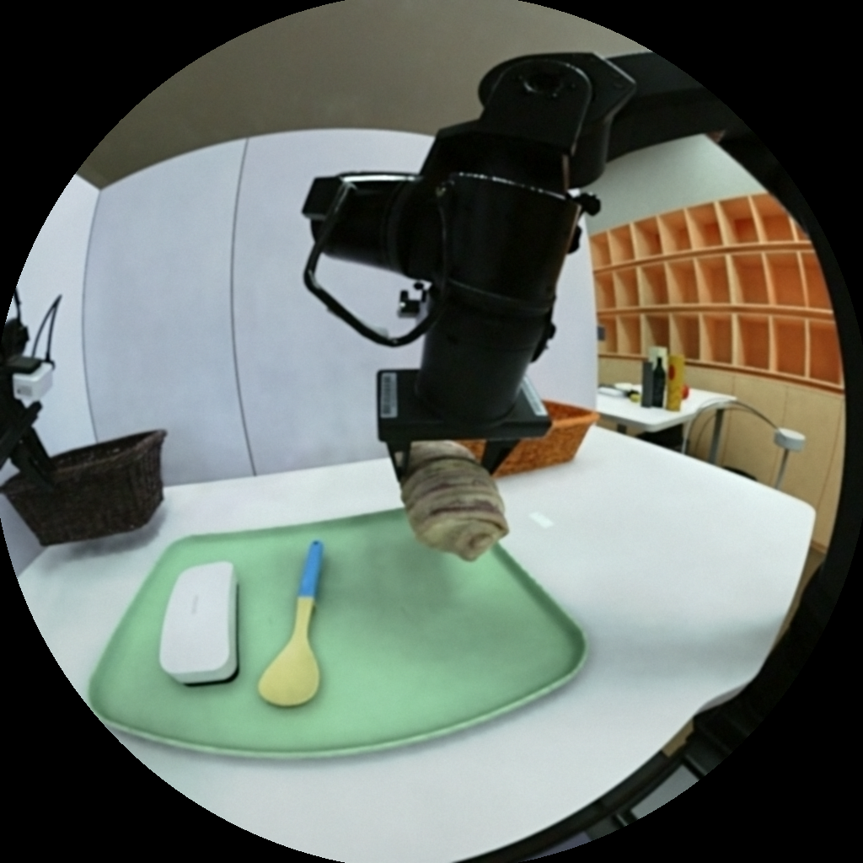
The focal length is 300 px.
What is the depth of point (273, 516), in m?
0.37
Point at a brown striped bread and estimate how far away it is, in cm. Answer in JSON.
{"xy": [452, 495], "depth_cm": 18.1}
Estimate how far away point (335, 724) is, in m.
0.11
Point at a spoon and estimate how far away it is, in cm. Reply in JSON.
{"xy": [288, 680], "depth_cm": 13.5}
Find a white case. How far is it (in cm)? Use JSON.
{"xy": [211, 646], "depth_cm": 12.8}
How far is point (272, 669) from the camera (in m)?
0.14
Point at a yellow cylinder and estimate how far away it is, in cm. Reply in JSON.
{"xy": [676, 388], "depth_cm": 80.6}
